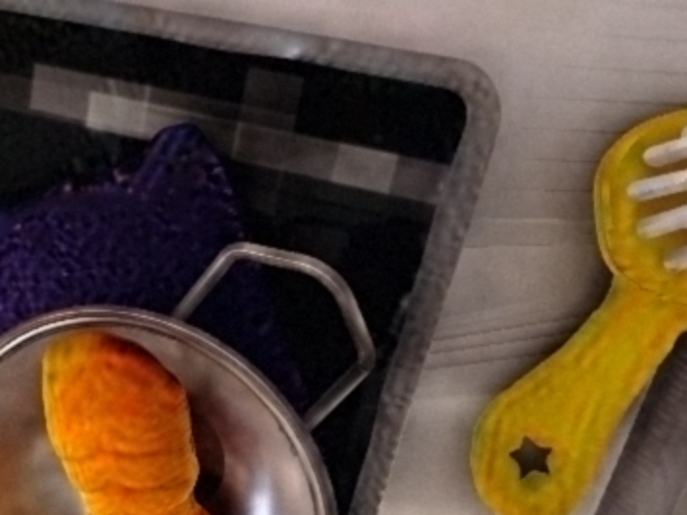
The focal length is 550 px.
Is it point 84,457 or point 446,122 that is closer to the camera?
point 84,457

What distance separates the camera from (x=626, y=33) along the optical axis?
5.20 inches

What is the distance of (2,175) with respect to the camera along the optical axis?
0.464 feet

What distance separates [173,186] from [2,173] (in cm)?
5.7

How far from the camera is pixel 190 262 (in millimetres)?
130

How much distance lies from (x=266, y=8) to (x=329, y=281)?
7.7cm

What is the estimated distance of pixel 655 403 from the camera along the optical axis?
13.9cm

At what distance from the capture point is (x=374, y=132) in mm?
134

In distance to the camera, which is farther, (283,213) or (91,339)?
(283,213)

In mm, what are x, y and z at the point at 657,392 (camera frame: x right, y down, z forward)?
(69, 31, 139)

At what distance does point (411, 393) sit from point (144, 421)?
69mm

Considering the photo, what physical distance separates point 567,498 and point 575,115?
0.293 ft

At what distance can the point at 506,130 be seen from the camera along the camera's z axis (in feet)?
0.446

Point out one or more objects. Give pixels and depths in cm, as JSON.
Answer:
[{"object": "orange-yellow toy", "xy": [101, 426], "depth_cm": 9.8}]

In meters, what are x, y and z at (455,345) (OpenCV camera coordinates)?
(0.026, 0.023, 0.144)

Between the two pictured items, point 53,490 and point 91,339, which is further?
point 53,490

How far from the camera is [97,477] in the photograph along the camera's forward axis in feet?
0.331

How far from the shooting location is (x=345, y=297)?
9.7 cm
